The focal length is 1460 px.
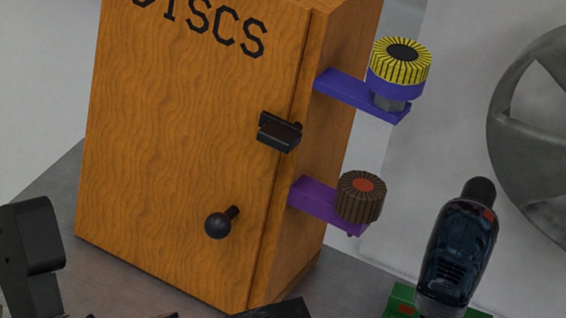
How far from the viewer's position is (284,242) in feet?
4.24

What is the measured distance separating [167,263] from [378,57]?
32.8 cm

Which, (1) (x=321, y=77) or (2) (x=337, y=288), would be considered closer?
(1) (x=321, y=77)

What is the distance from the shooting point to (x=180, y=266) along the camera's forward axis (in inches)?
52.32

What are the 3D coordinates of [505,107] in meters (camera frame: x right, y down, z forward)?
(0.219, -0.051, 1.440)

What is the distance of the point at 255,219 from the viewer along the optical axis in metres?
1.26

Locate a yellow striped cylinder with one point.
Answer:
(409, 65)

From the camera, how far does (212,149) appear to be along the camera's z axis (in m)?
1.25

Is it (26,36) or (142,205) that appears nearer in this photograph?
(142,205)

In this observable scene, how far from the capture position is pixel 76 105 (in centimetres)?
182.0

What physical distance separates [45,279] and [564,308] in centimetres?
83.5

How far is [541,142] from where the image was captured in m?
1.42

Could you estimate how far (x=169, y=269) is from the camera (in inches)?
52.66

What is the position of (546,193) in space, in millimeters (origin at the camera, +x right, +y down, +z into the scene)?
(261, 34, 1451)

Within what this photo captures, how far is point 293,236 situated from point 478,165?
12.73 inches

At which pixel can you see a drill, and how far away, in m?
(466,216), 1.212 m

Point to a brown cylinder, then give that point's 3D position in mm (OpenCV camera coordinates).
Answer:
(367, 193), at (69, 28, 1202)

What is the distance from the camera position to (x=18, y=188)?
166.8cm

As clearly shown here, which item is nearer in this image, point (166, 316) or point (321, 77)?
point (166, 316)

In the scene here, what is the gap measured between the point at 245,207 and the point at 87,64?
69.8cm
